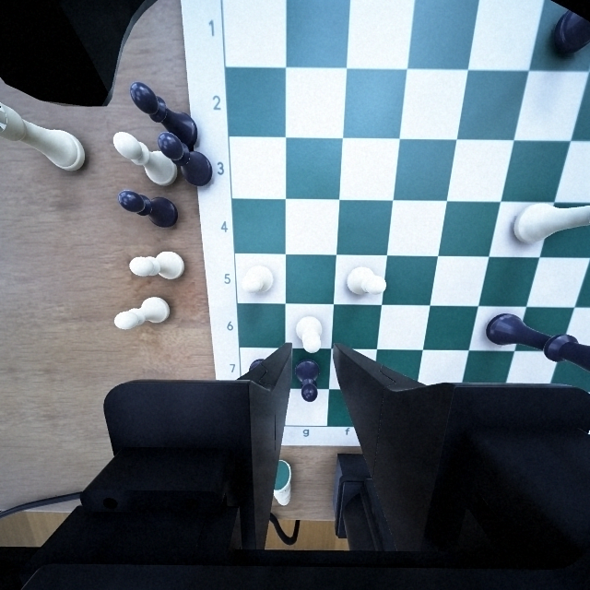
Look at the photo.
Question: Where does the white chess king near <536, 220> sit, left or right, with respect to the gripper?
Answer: Right.

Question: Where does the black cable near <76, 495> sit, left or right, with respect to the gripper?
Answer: Left.

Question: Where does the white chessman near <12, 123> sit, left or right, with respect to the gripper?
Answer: Left.

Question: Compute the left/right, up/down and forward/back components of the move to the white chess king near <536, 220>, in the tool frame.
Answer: 151 mm right, 80 mm up, 28 mm forward.

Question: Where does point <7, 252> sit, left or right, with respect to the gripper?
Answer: Left.

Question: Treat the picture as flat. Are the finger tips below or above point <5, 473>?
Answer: Above.

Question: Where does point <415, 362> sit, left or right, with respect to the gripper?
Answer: Right.

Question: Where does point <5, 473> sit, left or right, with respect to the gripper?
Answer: Left.

